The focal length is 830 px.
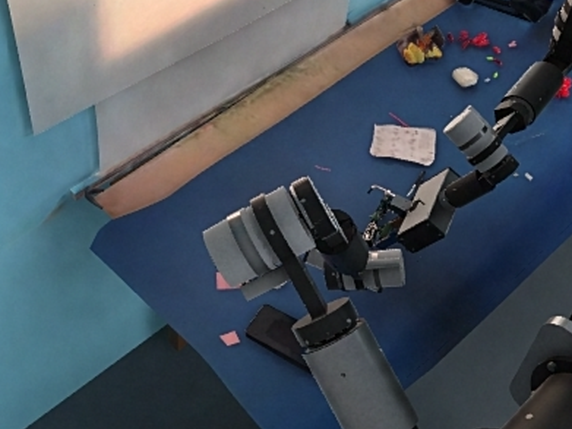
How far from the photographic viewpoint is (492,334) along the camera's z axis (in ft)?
8.251

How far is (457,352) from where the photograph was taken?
2465mm

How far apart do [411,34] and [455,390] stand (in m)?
0.974

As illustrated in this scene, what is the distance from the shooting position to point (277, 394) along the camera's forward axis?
1.465 m

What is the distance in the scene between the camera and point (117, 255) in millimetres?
1612

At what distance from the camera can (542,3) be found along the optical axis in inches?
87.47

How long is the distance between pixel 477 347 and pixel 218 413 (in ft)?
2.512

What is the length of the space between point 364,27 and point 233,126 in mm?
516

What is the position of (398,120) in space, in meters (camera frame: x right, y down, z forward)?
(0.255, -0.216, 1.932)

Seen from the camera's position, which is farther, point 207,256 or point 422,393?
point 422,393

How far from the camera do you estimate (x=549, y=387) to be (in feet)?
3.489

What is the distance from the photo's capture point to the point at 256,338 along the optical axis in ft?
4.965

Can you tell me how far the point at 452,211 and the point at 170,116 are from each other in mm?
660

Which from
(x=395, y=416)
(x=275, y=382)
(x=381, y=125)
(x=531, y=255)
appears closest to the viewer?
(x=395, y=416)

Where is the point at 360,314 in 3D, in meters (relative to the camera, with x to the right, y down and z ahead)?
(0.135, 0.181, 1.591)

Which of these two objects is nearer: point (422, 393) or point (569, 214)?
point (569, 214)

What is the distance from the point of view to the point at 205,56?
5.776 ft

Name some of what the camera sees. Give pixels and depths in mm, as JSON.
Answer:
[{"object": "off-white sheet", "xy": [405, 144], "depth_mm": 1872}]
